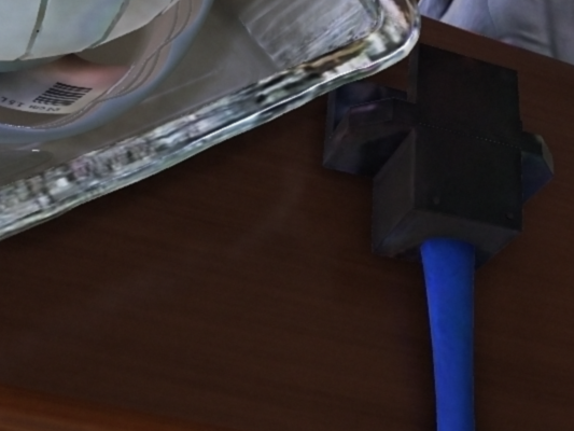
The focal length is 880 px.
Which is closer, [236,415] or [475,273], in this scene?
[236,415]

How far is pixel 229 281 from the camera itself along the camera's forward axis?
13.65 inches

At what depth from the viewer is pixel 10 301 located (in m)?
0.313

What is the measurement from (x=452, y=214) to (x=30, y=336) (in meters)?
0.165

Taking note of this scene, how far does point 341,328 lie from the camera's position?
1.155ft

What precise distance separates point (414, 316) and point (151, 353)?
0.113 m

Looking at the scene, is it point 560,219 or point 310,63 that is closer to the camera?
point 310,63

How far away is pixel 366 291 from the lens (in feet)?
1.200

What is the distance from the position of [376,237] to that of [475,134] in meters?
0.060

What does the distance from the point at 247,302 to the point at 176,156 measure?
7.8 cm

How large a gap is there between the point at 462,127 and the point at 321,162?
6.5cm

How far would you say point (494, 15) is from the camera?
3.955ft

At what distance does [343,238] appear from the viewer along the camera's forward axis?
1.236 ft

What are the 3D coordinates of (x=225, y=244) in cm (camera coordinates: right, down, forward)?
(-2.5, 1.1, 35.6)

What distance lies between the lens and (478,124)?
0.375 meters

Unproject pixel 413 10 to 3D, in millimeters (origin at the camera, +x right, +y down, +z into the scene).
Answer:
(53, -86, 369)

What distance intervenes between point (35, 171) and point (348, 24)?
5.77 inches

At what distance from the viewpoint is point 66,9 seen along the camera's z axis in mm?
279

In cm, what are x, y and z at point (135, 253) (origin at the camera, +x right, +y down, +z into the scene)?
(-5.8, 1.5, 34.0)

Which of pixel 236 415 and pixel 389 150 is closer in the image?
pixel 236 415

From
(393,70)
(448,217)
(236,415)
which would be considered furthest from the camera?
(393,70)

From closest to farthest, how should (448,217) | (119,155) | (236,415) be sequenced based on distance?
(119,155) < (236,415) < (448,217)

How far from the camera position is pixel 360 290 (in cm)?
36.5
